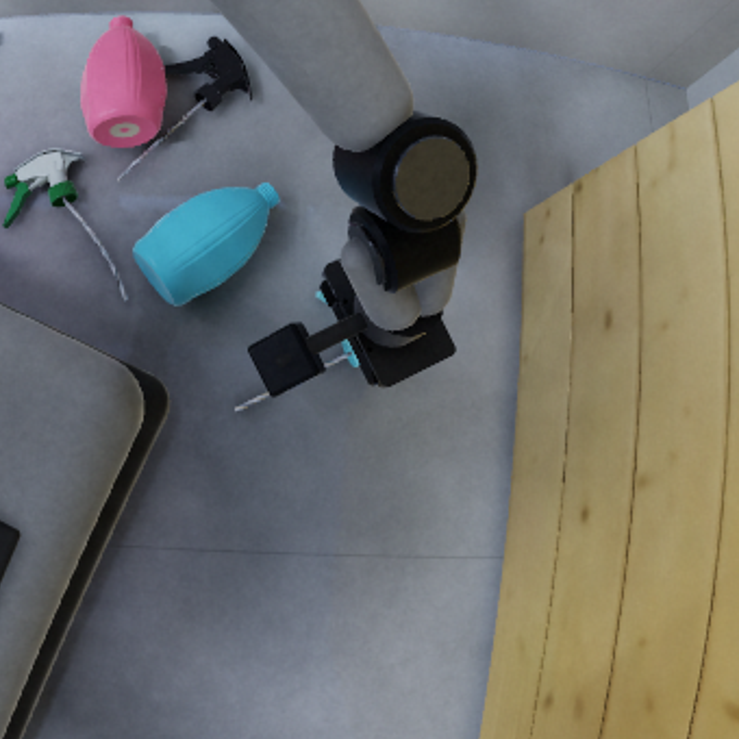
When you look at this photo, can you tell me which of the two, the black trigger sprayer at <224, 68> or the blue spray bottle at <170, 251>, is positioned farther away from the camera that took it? In this photo, of the black trigger sprayer at <224, 68> and the blue spray bottle at <170, 251>, the more distant one is the black trigger sprayer.
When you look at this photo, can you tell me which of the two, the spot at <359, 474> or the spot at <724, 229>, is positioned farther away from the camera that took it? In this photo, of the spot at <359, 474> and the spot at <724, 229>, the more distant one is the spot at <359, 474>.
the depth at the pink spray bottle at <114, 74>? The camera is separated from the pink spray bottle at <114, 74> by 61.3 cm.
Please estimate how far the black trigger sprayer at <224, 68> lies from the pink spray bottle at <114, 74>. Straight-line distance, the black trigger sprayer at <224, 68> to the pink spray bottle at <114, 74>: 13.0 cm.
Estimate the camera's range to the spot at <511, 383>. The spot at <511, 383> sits 74.1 cm from the camera.
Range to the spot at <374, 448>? The spot at <374, 448> is at a depth of 70.2 cm.
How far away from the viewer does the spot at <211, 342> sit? Measured from the camera, the spot at <211, 342> is 68.2 cm away.
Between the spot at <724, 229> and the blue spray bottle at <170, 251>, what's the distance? The blue spray bottle at <170, 251> lies at a distance from the spot at <724, 229> of about 44.3 cm.
